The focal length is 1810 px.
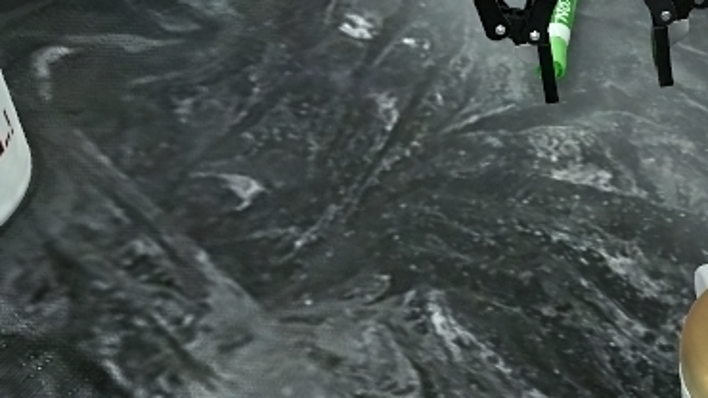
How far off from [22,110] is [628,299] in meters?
0.44

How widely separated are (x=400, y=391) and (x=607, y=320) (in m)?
0.12

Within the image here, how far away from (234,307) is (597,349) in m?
0.22

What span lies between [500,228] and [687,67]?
0.541 feet

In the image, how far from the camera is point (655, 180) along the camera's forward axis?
3.479ft

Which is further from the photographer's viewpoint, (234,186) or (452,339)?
(234,186)

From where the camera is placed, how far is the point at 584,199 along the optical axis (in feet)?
3.48

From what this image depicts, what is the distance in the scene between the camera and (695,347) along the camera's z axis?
839 millimetres

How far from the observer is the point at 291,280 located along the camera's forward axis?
41.92 inches

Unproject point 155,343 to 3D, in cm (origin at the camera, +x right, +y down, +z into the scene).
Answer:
(-11.5, 8.4, 105.3)

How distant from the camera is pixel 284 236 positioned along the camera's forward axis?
1.09 meters

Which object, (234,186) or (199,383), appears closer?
(199,383)

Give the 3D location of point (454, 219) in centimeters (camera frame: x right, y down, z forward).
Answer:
(5.9, 1.2, 107.2)

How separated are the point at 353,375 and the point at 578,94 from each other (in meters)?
0.24

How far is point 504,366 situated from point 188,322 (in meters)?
0.19

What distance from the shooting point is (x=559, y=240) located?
1045mm

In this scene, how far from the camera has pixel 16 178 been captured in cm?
114.1

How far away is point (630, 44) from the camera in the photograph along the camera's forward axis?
3.739 feet

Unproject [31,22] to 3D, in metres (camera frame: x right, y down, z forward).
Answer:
(-0.225, -0.124, 1.272)

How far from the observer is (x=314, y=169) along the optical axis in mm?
1122
